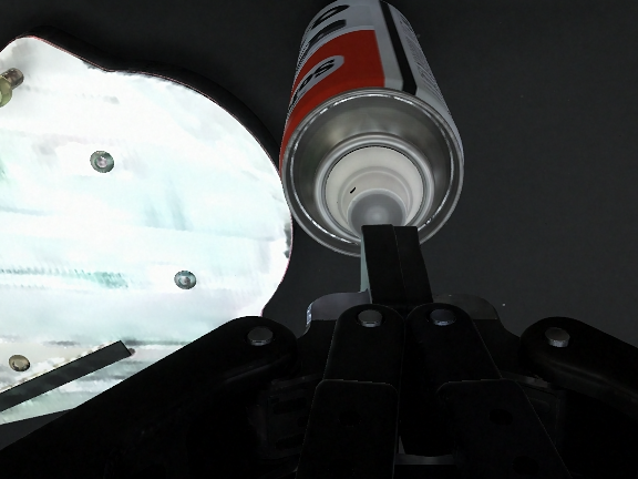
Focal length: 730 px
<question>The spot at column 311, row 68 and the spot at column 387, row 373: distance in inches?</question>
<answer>5.6</answer>
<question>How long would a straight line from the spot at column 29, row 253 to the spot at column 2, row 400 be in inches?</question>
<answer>3.7</answer>
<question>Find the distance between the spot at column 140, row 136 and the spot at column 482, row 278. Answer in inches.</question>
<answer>7.3</answer>
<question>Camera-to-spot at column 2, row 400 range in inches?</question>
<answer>15.4</answer>
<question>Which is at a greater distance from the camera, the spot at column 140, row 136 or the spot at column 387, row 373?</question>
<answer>spot at column 140, row 136</answer>
